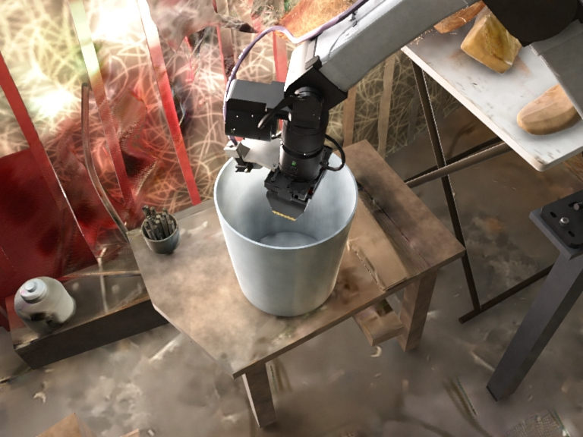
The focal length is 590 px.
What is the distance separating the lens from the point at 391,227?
1111mm

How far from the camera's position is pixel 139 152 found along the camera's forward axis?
128.4 centimetres

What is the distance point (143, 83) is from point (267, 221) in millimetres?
376

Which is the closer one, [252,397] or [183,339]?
[252,397]

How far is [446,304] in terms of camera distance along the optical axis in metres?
1.466

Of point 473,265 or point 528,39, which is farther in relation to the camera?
point 473,265

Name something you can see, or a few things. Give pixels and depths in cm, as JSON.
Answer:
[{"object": "small white bottle", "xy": [51, 312], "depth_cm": 125.7}]

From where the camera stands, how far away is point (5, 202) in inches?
46.08

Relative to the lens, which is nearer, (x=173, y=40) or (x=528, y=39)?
(x=528, y=39)

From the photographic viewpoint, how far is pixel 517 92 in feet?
3.166

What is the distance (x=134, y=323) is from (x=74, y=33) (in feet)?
2.260

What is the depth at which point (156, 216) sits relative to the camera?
3.514 ft

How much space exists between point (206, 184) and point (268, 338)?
1.815ft

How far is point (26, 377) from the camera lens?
1.354 meters

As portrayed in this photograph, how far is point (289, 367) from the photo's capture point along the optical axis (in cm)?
137.8

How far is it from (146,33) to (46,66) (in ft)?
0.599

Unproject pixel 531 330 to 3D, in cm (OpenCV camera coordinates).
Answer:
(43.5, 20.3, 106.3)

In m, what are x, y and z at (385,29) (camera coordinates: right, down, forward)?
(0.096, -0.193, 0.601)
